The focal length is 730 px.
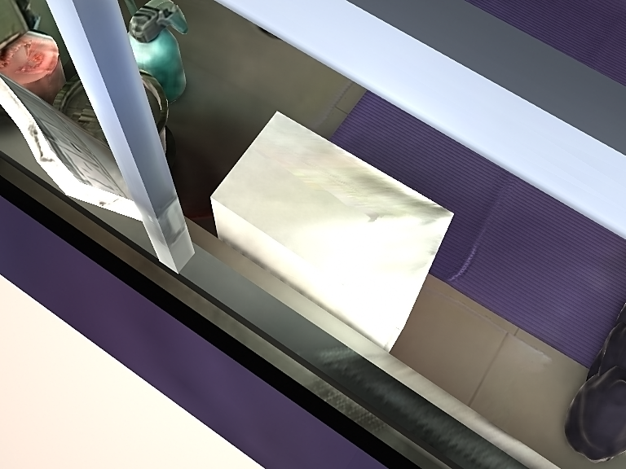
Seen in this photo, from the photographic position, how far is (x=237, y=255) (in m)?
1.442

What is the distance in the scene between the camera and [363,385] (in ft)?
4.230

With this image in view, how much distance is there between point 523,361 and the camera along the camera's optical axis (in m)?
1.589

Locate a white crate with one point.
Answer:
(297, 186)

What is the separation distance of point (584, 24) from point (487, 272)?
778 millimetres

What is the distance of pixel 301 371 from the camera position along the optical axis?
4.438 feet

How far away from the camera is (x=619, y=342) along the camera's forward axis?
1.535 m

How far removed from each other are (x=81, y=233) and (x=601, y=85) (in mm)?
1213

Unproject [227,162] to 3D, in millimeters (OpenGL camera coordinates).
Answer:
(-207, 173, -1764)

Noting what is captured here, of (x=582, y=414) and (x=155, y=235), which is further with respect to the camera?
(x=582, y=414)

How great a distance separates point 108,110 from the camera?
34.51 inches

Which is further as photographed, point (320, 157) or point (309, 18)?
point (320, 157)

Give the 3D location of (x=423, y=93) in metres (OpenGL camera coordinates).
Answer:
(0.073, 0.094, -0.487)

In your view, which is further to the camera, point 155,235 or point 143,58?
point 143,58

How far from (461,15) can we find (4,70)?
1.444 meters

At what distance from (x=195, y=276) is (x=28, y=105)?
16.34 inches

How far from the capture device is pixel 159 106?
160.1cm

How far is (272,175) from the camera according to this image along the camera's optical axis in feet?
4.365
